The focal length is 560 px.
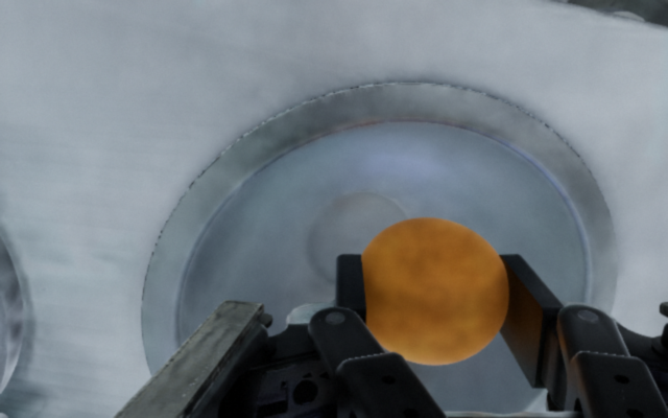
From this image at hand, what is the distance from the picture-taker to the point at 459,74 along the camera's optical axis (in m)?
0.164

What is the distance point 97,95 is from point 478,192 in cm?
14.6

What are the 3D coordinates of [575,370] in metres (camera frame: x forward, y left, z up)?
(0.103, -0.045, -0.030)

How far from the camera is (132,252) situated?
0.565 feet

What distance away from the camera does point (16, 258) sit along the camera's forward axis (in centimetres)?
16.8

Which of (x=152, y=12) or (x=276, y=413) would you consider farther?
(x=152, y=12)

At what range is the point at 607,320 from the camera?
0.123 meters

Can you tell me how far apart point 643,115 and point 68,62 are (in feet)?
0.563

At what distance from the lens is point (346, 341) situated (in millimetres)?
114

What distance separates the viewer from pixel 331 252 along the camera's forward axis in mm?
250

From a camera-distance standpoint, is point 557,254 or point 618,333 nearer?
point 618,333

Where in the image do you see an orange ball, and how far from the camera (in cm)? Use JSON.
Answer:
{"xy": [433, 310], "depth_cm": 14.3}

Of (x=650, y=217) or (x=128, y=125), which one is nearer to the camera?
(x=128, y=125)

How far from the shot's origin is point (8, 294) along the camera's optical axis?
0.539 feet

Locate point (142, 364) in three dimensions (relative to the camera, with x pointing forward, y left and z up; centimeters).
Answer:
(18.8, 6.5, -5.2)

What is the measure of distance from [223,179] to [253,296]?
87 mm

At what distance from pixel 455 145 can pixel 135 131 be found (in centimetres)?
11.3

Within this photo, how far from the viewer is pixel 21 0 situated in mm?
141
